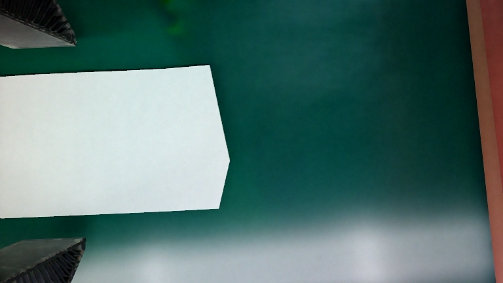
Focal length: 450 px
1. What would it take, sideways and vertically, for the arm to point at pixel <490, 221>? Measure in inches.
7.0 inches to the right, 1.3 inches down.
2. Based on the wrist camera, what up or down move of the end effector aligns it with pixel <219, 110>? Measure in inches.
0.5 inches up.
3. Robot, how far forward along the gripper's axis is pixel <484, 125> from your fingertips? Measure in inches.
0.3 inches.
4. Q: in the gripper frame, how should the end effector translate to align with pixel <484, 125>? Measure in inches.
6.8 inches to the right, 0.3 inches up.
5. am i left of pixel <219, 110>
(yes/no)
Yes.
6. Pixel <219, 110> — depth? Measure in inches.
7.5 inches.
